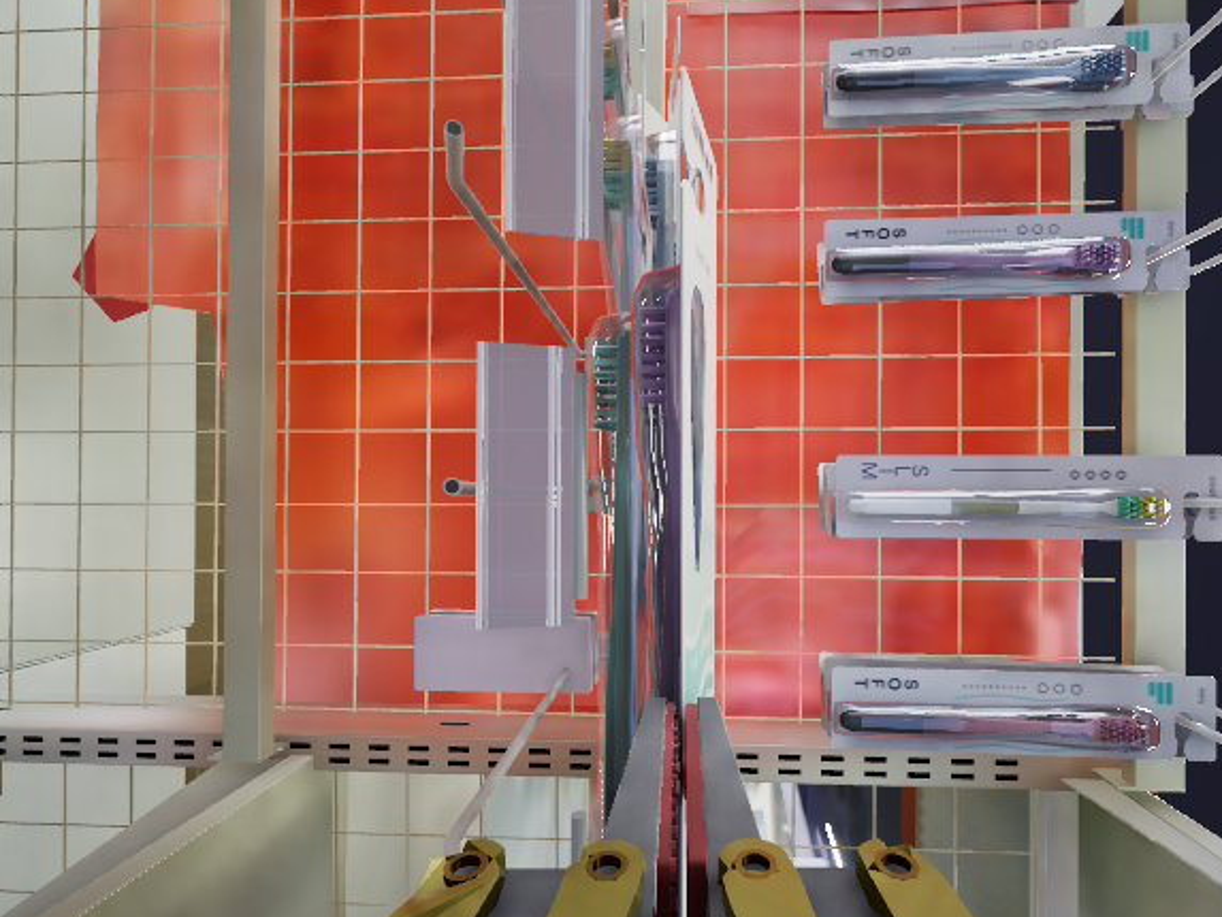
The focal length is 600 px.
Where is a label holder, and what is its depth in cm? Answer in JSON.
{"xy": [542, 30], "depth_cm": 15.6}
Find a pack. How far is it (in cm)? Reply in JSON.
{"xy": [901, 73], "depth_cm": 39.3}
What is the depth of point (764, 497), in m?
0.541
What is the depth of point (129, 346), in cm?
85.6
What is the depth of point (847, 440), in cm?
53.8
